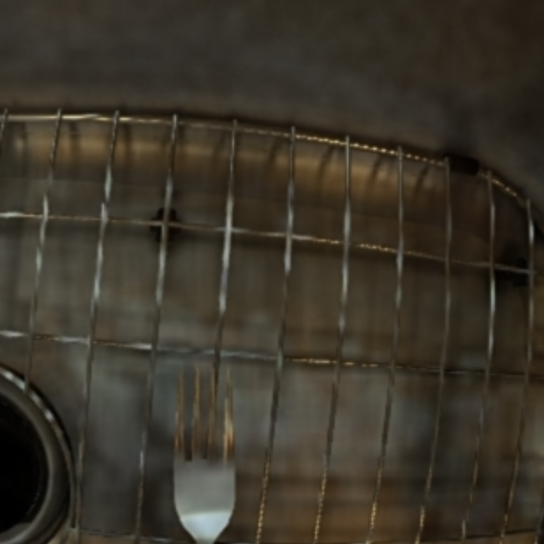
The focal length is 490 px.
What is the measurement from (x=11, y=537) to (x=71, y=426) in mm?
72

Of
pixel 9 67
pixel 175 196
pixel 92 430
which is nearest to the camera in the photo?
pixel 9 67

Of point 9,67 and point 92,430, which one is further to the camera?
point 92,430

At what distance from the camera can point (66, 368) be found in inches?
8.79

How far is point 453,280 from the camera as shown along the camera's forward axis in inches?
10.48

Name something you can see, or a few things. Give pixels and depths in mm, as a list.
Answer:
- metal sink grid (168, 227): 206 mm
- fork (205, 504): 186 mm

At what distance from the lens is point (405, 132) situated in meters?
0.236

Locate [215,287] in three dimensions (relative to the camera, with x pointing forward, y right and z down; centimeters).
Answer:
(24.2, -2.8, 0.8)

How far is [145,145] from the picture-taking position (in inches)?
9.34

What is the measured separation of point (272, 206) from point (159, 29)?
0.357ft

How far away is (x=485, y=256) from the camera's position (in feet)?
0.892

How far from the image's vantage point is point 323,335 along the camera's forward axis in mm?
249

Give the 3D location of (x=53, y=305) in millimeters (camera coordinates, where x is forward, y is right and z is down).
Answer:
(226, -107, 15)

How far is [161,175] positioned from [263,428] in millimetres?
137

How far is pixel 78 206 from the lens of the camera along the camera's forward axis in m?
0.233

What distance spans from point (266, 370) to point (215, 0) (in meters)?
0.168

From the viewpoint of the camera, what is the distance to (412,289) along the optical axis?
0.857ft

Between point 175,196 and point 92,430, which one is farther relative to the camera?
point 175,196
